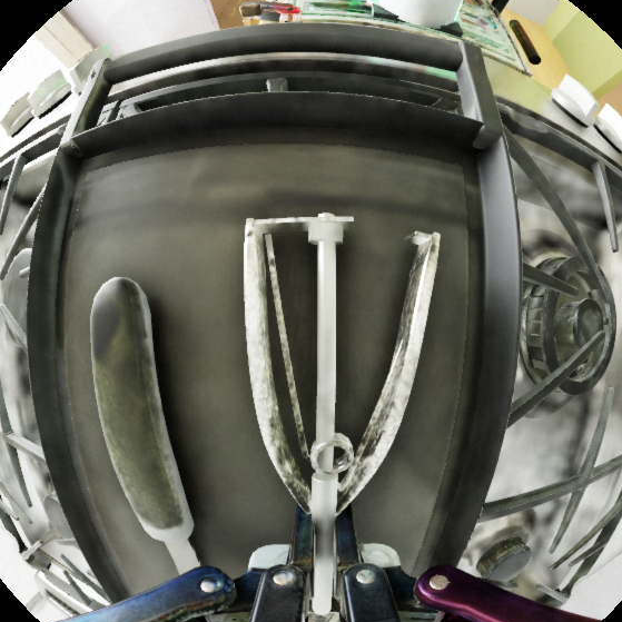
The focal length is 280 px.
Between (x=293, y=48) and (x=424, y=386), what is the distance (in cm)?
16.9

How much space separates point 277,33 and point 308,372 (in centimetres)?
16.0

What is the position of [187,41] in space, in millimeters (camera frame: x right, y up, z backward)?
(-68, 146, -92)

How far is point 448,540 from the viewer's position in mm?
91

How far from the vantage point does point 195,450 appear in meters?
0.10

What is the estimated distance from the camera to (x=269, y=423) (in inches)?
3.06

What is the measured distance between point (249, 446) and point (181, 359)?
43 millimetres

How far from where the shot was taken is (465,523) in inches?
3.35

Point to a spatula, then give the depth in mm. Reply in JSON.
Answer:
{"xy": [129, 420], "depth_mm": 82}

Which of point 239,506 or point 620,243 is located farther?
point 620,243

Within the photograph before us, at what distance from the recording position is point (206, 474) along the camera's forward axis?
9.9cm

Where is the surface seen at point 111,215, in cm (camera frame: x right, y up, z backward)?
(-9.1, 4.5, -10.2)

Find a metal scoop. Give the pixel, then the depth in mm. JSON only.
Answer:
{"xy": [270, 425], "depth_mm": 78}

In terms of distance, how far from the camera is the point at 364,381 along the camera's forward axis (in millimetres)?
98

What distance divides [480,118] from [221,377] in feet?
0.49

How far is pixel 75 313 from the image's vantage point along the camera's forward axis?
0.10 m

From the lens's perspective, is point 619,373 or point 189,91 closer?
point 189,91

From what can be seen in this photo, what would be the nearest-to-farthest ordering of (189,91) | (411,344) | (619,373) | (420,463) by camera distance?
1. (411,344)
2. (420,463)
3. (189,91)
4. (619,373)

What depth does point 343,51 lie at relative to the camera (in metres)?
0.10
